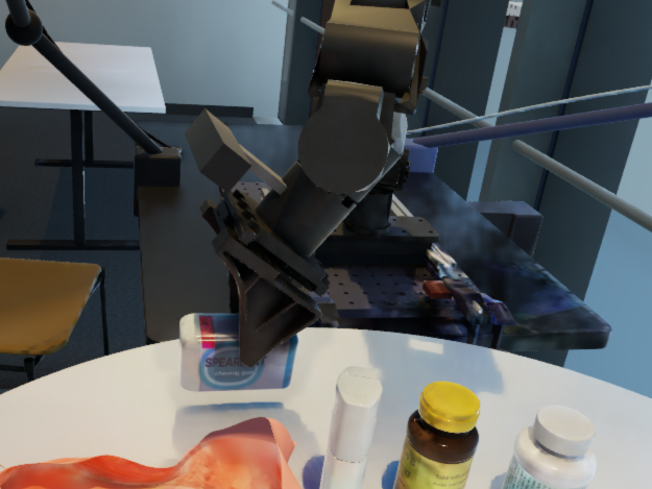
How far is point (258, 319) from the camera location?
558mm

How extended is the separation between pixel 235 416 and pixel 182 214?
0.574 meters

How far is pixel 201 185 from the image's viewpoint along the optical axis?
1267mm

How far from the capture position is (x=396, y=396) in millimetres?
676

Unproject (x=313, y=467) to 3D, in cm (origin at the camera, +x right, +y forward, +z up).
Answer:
(-1.0, 57.2, -17.9)

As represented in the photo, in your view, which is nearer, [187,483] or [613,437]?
[187,483]

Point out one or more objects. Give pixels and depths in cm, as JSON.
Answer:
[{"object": "white bottle", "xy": [554, 478], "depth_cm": 50.3}]

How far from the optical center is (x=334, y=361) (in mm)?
715

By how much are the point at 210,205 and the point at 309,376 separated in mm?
211

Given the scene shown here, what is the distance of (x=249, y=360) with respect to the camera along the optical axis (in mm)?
575

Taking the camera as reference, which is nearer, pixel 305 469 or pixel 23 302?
pixel 305 469

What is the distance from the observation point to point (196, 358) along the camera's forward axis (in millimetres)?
568

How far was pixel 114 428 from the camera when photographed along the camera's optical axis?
579 millimetres

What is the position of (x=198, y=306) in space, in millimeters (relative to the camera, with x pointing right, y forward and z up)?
(-156, 871, -76)

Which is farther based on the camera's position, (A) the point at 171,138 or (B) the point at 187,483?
(A) the point at 171,138

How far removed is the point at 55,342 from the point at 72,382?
0.693m

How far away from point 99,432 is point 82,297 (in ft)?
3.064

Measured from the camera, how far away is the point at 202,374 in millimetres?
579
